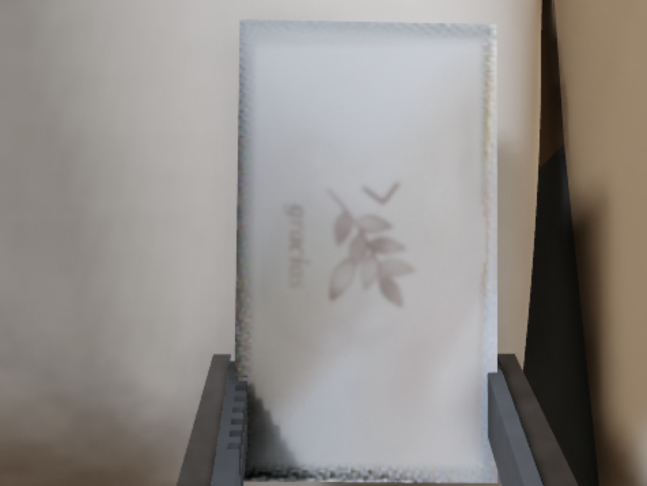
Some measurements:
Pixel 407,278: less than 0.5 m from camera? Return JSON. -> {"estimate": true}
How far away does the card located at 344,398 sit from the point where this was shot in meters? No need to be exact. Return JSON. -> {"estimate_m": 0.20}
How much distance separates the camera from pixel 412,143 in meters? No need to be exact. Return JSON. -> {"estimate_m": 0.21}
Relative to the camera, is pixel 598,327 nearer than pixel 4,353? Return JSON. -> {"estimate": false}
Pixel 339,358 is how far from the camera in meters? No need to be exact. Return JSON. -> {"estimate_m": 0.20}
Which is nearest the camera out of pixel 590,164 and pixel 98,89? Return JSON. -> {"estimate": "pixel 98,89"}
How far is pixel 590,164 away from the card located at 344,398 in meters? No need to be exact. Return JSON. -> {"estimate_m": 0.14}
